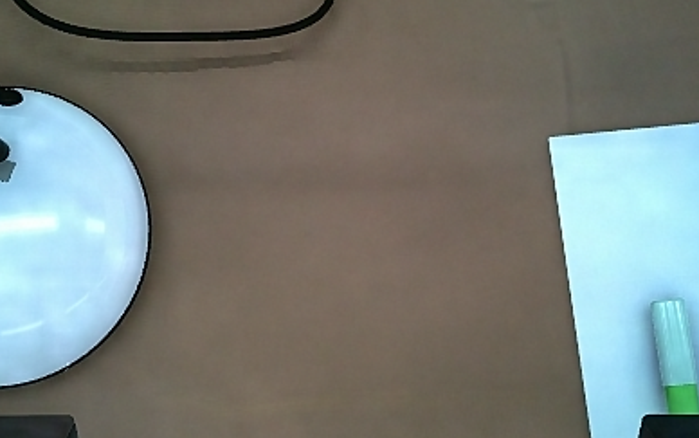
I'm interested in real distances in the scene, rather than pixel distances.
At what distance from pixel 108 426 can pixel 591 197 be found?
0.820 ft

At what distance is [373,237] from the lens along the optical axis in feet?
1.690

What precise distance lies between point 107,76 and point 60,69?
23mm

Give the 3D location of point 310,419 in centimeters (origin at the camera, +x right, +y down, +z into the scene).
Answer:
(-1.8, 9.2, 50.0)

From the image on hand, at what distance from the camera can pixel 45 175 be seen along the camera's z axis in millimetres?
478

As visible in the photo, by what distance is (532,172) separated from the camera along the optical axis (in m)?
0.524

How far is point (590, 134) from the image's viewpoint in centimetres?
52.5

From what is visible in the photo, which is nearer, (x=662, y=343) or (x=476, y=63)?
(x=662, y=343)

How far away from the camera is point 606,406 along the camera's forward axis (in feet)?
1.650

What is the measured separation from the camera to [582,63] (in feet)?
1.752

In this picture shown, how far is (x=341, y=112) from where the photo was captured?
20.67 inches

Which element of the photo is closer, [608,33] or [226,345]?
[226,345]

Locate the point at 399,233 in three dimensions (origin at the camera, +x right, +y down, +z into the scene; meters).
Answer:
(0.023, 0.007, 0.516)

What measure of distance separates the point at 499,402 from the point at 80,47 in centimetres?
26.3

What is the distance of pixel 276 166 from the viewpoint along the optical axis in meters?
0.519

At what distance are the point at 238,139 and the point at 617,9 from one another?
19.7cm

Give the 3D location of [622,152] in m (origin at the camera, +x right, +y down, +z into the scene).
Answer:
(0.131, -0.032, 0.524)

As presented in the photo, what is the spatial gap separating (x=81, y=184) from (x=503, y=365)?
0.690ft

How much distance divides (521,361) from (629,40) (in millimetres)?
167

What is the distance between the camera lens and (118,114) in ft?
1.707
